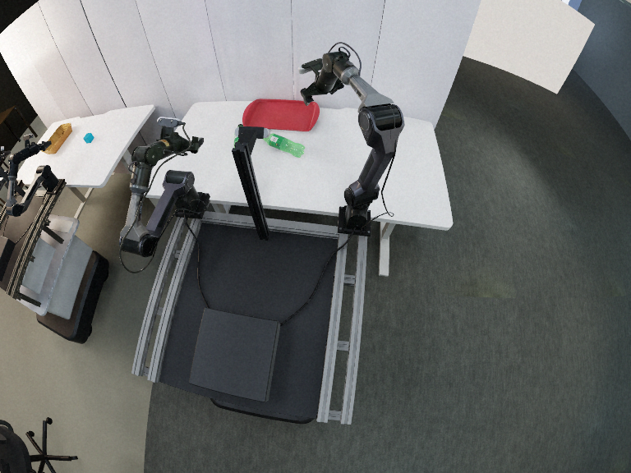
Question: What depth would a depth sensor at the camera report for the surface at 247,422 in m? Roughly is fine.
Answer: Around 1.3 m

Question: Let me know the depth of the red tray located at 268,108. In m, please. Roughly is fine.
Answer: Around 1.3 m

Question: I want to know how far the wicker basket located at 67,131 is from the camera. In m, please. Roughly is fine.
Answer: Around 1.3 m

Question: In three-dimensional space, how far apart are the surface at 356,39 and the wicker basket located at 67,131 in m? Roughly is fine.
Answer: Around 2.0 m

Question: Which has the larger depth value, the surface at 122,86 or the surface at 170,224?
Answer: The surface at 170,224

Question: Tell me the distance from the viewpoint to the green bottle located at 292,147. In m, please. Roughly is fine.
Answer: Around 1.1 m

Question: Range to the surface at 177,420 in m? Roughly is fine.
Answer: Around 1.2 m

